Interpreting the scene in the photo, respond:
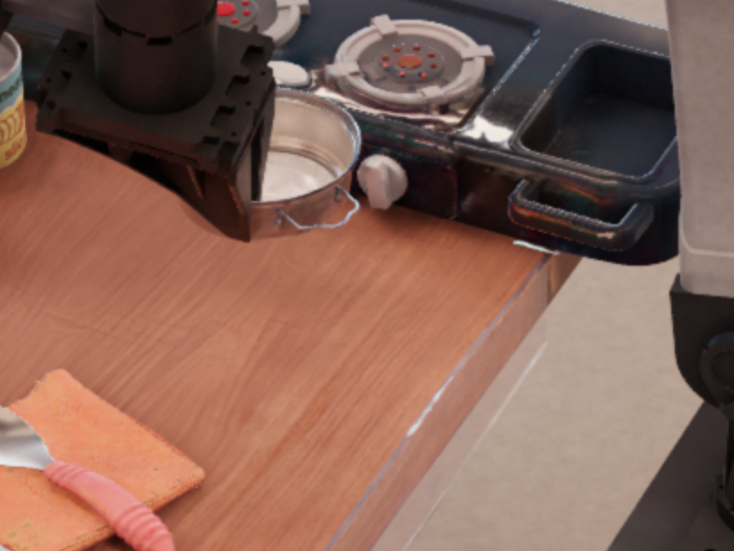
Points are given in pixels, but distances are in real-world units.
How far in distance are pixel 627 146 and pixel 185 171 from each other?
30.0 centimetres

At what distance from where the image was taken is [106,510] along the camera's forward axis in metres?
1.81

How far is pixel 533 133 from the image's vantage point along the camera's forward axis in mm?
2018

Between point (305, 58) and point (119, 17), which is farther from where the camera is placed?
point (305, 58)

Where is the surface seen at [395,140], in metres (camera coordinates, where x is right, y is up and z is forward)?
(0.015, 0.070, 2.006)

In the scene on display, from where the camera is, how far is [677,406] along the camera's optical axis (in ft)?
9.94

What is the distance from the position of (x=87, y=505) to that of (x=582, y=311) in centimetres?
134.2

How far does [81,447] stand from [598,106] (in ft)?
1.25

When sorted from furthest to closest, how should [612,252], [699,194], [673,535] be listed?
[612,252] > [673,535] > [699,194]

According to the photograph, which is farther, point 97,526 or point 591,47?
point 591,47

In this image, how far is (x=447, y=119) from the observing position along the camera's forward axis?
6.628ft

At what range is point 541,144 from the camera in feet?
6.67

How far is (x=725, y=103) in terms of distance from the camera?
5.482 ft

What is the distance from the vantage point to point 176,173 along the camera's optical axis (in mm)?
1853

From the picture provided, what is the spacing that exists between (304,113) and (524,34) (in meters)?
0.19

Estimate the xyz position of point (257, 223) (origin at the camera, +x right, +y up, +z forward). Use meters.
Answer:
(-0.053, 0.025, 1.879)

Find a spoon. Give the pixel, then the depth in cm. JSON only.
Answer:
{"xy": [119, 507], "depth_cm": 180.8}

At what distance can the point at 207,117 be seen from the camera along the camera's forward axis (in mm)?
1798
